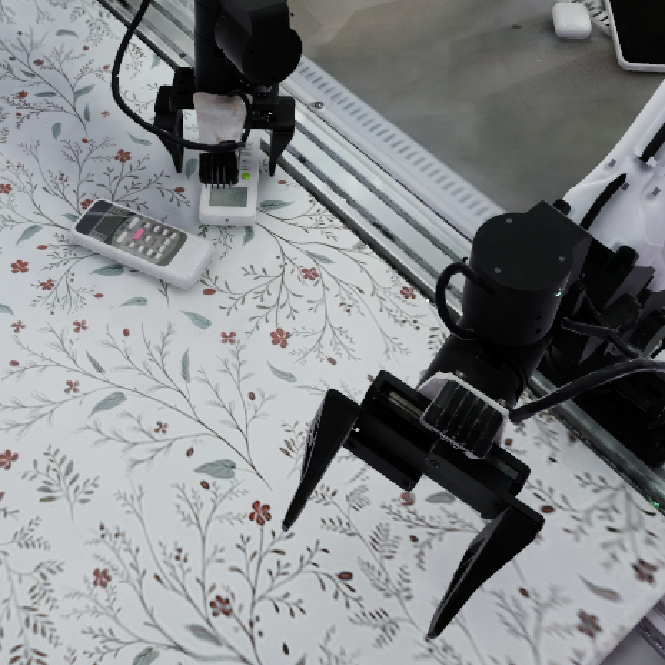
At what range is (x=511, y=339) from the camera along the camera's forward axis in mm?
587

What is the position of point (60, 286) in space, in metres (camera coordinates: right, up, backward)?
(-0.251, 0.043, -0.883)

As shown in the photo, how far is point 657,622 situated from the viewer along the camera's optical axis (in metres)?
0.779

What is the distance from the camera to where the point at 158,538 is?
2.481 ft

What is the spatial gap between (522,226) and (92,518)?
1.338ft

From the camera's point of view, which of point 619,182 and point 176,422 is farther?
point 176,422

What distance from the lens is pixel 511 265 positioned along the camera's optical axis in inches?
21.79

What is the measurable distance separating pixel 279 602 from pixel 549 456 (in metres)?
0.250

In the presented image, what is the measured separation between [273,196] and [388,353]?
21.2cm

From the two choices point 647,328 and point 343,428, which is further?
point 647,328

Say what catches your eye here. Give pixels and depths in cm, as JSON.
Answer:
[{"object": "phone", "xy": [638, 36], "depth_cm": 112.3}]

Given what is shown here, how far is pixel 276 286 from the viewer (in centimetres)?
89.9

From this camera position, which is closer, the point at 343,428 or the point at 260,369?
the point at 343,428

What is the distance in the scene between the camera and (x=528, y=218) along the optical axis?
573 millimetres

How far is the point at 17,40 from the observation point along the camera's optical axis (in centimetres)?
108.0

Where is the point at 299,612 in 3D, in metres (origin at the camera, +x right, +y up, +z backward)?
(-0.025, -0.199, -0.733)

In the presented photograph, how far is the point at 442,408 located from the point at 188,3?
80.0 centimetres

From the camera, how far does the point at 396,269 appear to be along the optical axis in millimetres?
949
